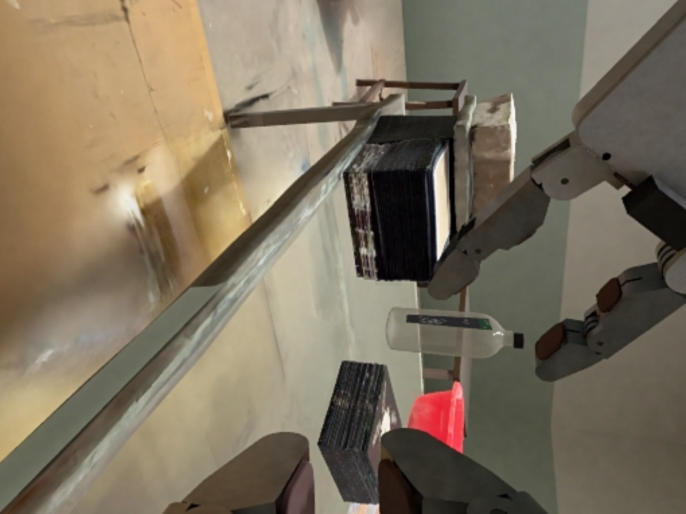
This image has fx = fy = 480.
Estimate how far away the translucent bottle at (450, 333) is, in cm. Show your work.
Physical size ≈ 22.4 cm
Edges: (386, 329), (512, 337)
Size in pixels = √((512 − 386)² + (337 − 329)²) = 126 px
Depth = focal length × physical size / size in pixels = 480 × 22.4 / 126 = 85.3 cm
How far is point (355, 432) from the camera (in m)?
0.58
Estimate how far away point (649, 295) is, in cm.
34.5
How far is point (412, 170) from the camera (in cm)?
61.2
